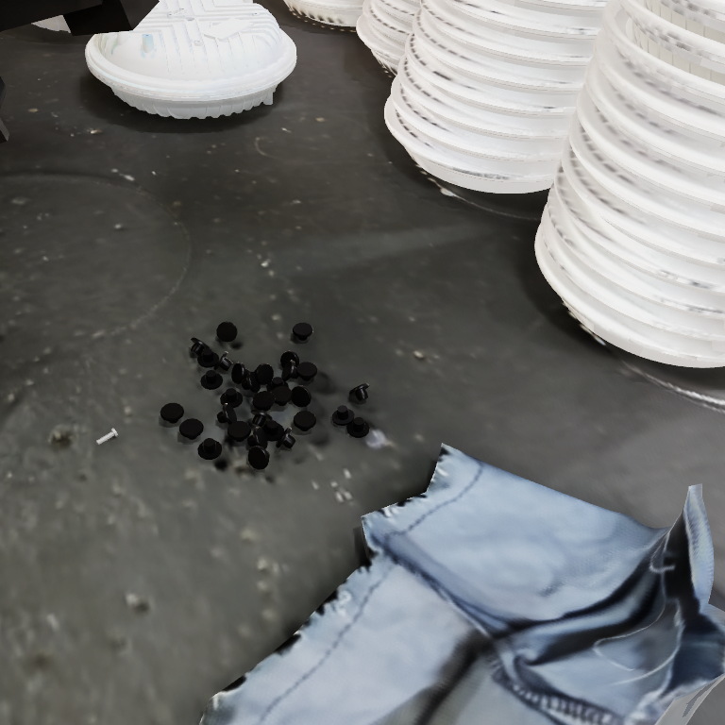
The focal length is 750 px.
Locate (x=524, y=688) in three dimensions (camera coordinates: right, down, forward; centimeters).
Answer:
(5.3, 10.6, 24.4)

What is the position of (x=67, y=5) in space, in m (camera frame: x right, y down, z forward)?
(-0.095, -0.115, 0.240)

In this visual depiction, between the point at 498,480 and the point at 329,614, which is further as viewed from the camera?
the point at 498,480

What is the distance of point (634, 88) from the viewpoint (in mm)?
342

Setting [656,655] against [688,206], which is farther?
[688,206]

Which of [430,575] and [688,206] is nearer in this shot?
[430,575]

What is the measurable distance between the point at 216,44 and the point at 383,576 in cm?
43.5

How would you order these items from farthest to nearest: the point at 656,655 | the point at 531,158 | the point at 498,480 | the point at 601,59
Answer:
the point at 531,158 > the point at 601,59 > the point at 498,480 > the point at 656,655

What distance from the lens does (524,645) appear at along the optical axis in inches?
10.51

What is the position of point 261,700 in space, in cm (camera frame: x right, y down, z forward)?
(-3.5, 11.8, 26.1)

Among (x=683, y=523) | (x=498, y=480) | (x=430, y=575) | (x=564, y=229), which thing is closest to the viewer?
(x=683, y=523)

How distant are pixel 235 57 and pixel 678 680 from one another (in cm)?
50.7

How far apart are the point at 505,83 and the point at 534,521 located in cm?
28.5

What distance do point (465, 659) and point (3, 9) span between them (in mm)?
266

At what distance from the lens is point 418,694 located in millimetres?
259

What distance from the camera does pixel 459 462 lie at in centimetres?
34.5

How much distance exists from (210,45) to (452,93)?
197mm

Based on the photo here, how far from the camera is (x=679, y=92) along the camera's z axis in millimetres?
333

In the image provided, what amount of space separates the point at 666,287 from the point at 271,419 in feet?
0.69

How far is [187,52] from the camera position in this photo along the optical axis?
0.55 metres

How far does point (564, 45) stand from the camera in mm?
456

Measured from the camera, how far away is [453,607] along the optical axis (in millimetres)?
288

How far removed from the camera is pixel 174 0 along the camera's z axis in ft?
2.05
